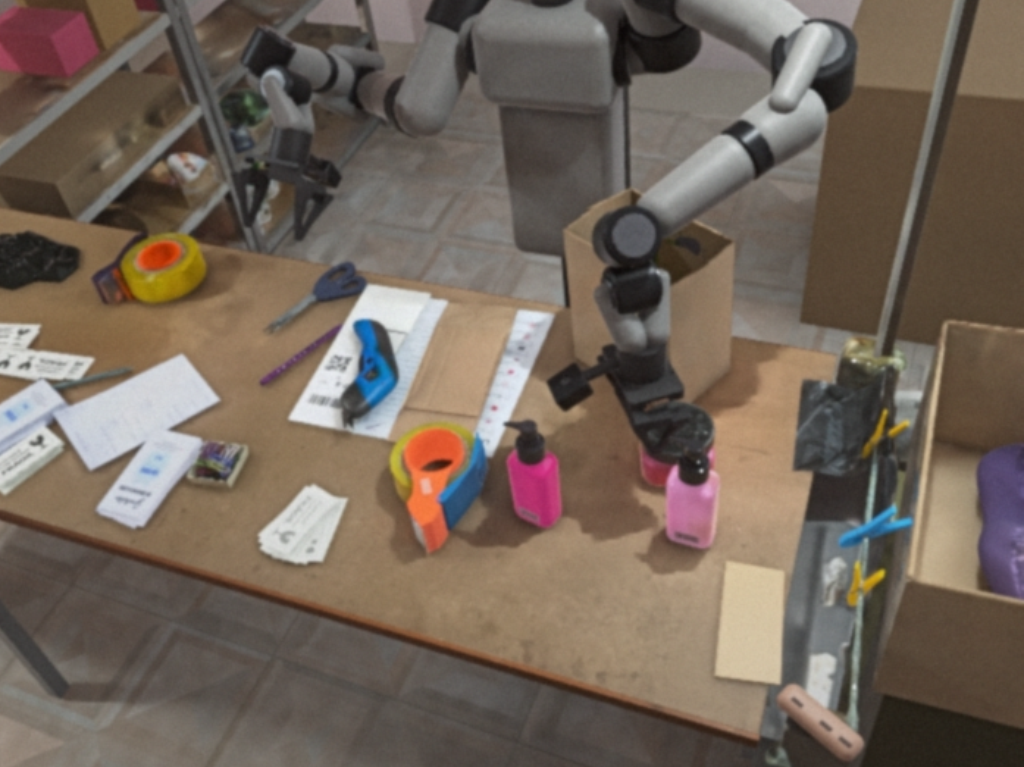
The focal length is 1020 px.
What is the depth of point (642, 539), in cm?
123.0
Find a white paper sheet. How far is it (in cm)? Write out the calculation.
Location: (143, 394)
Opposite edges: (71, 442), (199, 374)
Apparent size = sqrt((199 - 71)**2 + (442 - 374)**2) = 145 px
True size ~ 20.5 cm
Distance = focal length * true size / apparent size = 1020 * 20.5 / 145 = 144.2 cm
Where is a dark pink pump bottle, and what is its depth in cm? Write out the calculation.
Location: (547, 509)
Opposite edges: (512, 489), (559, 486)
Apparent size = sqrt((559 - 512)**2 + (489 - 486)**2) = 47 px
True size ~ 5.7 cm
Distance = focal length * true size / apparent size = 1020 * 5.7 / 47 = 123.7 cm
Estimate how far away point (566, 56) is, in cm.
132.9
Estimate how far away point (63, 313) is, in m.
1.70
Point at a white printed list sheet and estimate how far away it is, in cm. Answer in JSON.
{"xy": [519, 353], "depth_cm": 148.3}
